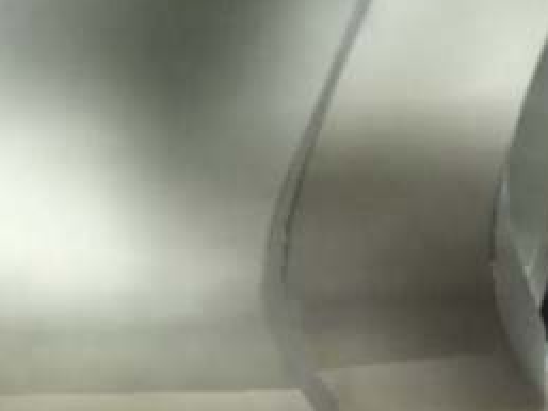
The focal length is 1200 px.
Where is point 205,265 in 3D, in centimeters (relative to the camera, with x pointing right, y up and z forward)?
(-0.5, -0.5, 9.4)

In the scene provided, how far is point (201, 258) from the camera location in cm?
9.4

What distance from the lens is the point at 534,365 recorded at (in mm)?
108

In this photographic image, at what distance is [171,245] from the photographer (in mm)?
93

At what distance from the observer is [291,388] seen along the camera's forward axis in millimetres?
99

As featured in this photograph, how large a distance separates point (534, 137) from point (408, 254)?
68mm

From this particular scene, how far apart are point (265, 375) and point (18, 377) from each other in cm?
2.0

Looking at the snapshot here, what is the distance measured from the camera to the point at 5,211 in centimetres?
9.1

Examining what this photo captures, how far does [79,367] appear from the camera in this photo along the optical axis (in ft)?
0.314

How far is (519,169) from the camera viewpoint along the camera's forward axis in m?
0.159

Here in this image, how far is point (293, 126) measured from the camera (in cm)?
9.4

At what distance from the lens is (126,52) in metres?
0.093

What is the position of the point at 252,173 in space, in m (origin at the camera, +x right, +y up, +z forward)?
(-0.002, 0.002, 0.094)

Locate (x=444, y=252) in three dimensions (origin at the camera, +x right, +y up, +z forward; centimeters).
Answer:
(1.4, -0.4, 9.9)

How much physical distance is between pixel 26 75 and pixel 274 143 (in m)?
0.020
